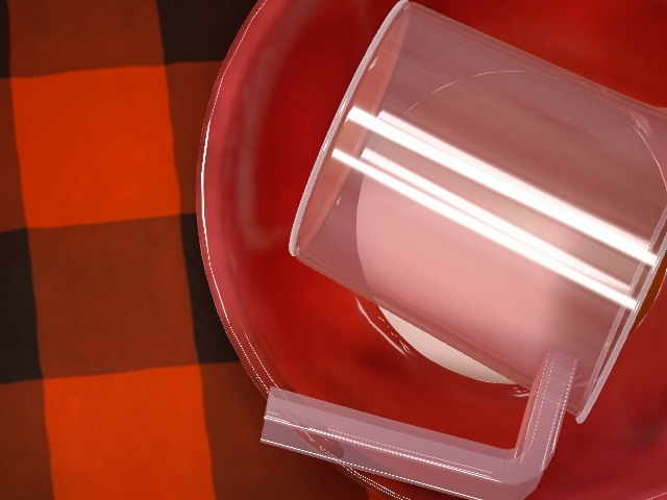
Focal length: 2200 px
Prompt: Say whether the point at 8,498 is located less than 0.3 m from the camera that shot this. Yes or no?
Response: No

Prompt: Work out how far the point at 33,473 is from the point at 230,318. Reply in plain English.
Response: The straight-line distance between the point at 33,473 and the point at 230,318 is 0.087 m.

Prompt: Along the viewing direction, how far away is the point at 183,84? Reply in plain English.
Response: Measured from the camera, the point at 183,84 is 0.593 m away.

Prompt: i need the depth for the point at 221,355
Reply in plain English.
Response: The distance between the camera and the point at 221,355 comes out to 0.582 m.

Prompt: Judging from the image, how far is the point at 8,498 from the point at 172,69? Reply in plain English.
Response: The actual distance between the point at 8,498 and the point at 172,69 is close to 0.122 m.

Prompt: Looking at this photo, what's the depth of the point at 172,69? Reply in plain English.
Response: From where the picture was taken, the point at 172,69 is about 0.594 m away.

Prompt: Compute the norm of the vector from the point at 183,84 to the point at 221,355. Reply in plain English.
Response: The point at 183,84 and the point at 221,355 are 0.074 m apart.

